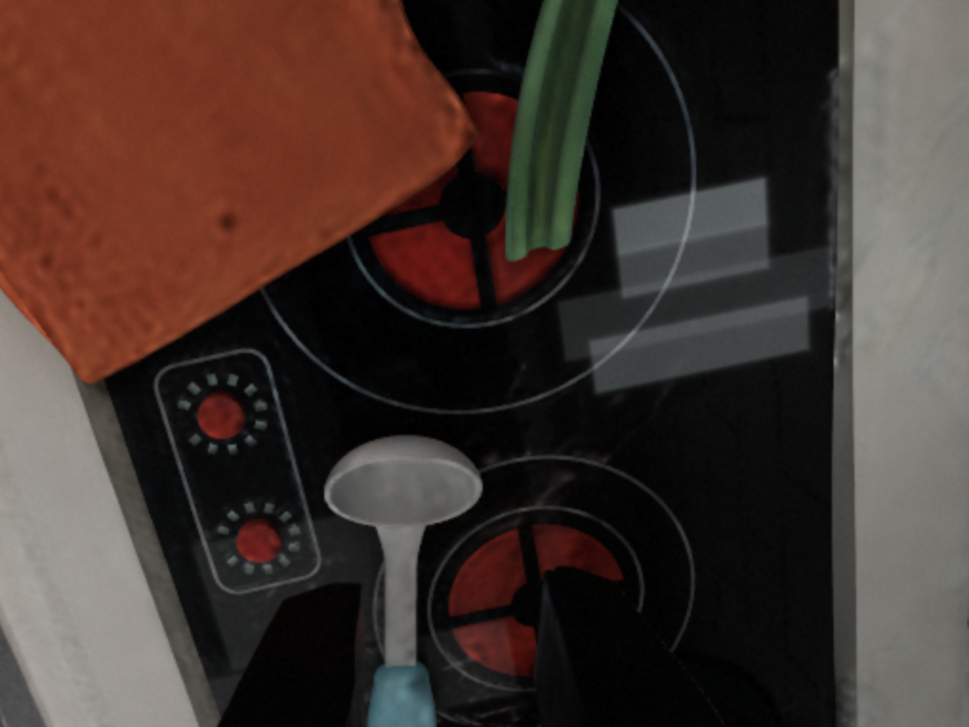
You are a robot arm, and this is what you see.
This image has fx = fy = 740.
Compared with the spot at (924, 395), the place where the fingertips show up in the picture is lower.
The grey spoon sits 6.7 cm from the gripper's fingertips.
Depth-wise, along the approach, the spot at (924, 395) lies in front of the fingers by 8.1 cm.
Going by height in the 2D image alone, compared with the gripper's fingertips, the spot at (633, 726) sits lower.
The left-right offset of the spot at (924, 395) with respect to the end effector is 13.5 cm right.
